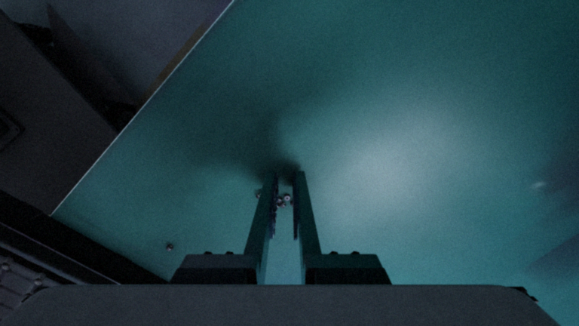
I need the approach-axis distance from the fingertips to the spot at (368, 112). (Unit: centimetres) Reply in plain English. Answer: The along-axis distance from the fingertips to the spot at (368, 112) works out to 0.6 centimetres.
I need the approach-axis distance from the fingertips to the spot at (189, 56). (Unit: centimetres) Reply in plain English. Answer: The along-axis distance from the fingertips to the spot at (189, 56) works out to 0.8 centimetres.
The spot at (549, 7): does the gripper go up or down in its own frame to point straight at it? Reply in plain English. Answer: To aim directly at the spot at (549, 7), the end effector must shift, in its own frame, up.
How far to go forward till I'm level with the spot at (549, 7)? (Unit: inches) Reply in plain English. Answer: The fingertips would come level with the spot at (549, 7) after a forward move of 0.2 inches.
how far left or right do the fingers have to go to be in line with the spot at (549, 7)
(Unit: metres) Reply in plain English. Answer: The lateral offset of the spot at (549, 7) from the gripper fingertips is 0.158 metres right.
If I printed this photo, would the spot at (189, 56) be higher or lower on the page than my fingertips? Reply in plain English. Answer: The spot at (189, 56) is higher in the photo.
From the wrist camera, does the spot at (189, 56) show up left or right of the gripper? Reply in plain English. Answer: Horizontally, the spot at (189, 56) is offset from the gripper to the left.
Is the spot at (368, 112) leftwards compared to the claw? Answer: nope
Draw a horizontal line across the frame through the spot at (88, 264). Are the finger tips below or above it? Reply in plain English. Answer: The finger tips appear above the spot at (88, 264) in the frame.
